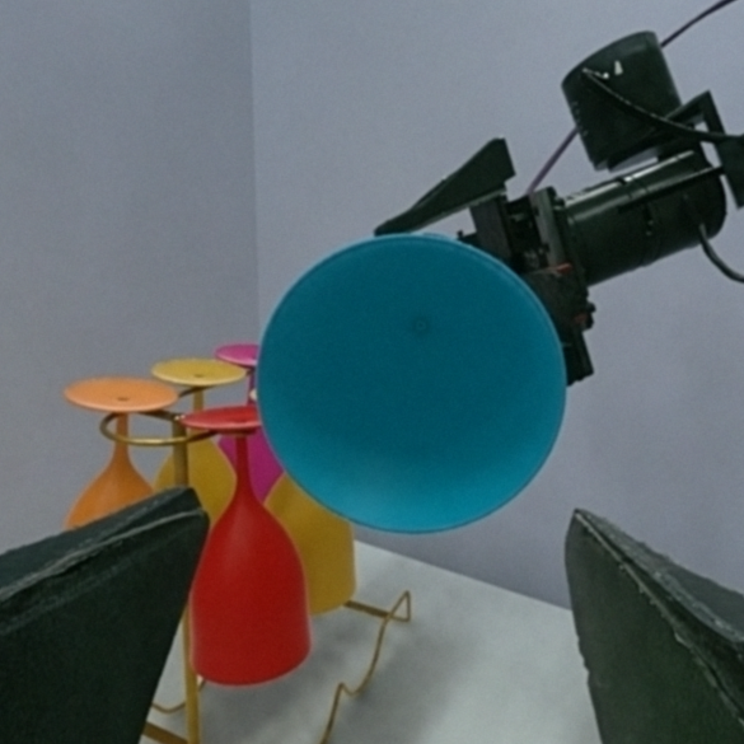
**Question:** Would a 10 centimetres slot accommodate the blue wine glass at (408, 352) widthwise?
A) Yes
B) No
**Answer:** A

**Question:** From the camera, how far is the orange wine glass at (132, 392)?
A) 44.6 centimetres
B) 74.5 centimetres
**Answer:** A

**Question:** Could you work out the distance between the red wine glass at (252, 636) and the blue wine glass at (408, 352)?
A) 33.4 centimetres
B) 22.7 centimetres
C) 15.5 centimetres
**Answer:** B

